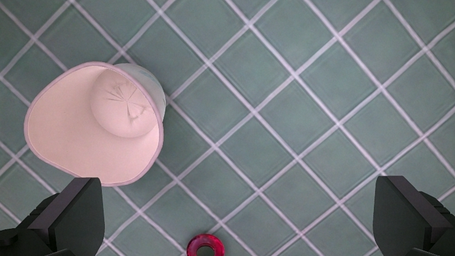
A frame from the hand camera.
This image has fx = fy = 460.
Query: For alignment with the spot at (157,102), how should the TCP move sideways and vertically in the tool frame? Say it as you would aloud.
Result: Left: five centimetres and up: one centimetre.
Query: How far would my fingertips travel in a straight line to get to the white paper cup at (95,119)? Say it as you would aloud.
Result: Twenty centimetres.
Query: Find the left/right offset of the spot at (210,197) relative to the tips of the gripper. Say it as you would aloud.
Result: Left: two centimetres.
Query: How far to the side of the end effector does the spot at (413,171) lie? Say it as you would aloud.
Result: Right: thirteen centimetres.
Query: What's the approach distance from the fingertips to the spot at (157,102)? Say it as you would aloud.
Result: Twelve centimetres.
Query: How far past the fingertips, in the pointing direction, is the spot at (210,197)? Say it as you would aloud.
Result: Eighteen centimetres.
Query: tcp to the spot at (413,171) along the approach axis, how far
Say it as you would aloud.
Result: Eighteen centimetres.
